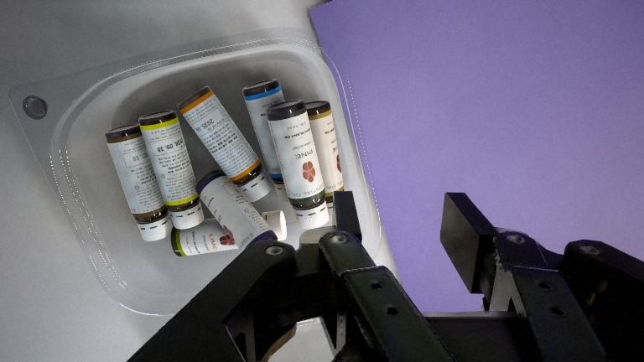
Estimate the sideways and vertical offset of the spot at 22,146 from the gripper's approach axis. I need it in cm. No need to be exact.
To line the gripper up with the spot at 22,146 in its own frame, it should move 23 cm to the left and 1 cm down.

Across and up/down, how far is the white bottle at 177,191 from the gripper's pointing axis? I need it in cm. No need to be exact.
You'd move 12 cm to the left and 3 cm down.

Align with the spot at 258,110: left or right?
From what I can see, left.

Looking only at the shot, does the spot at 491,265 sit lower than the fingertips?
Yes.

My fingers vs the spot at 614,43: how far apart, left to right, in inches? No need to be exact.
Just about 6 in to the right.

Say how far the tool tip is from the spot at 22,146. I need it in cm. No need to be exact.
I estimate 27 cm.

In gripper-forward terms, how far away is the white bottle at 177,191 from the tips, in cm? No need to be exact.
11 cm in the pointing direction.

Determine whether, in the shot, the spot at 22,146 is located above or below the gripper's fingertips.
In the shot, the spot at 22,146 is above the gripper's fingertips.

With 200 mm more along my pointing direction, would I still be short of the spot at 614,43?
no

